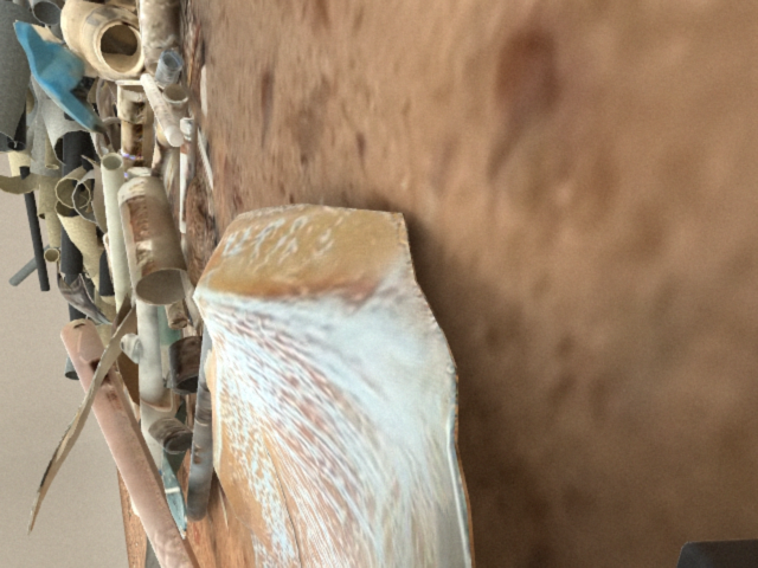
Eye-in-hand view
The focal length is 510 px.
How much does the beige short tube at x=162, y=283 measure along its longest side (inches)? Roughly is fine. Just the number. 5
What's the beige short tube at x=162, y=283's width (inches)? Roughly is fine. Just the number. 2
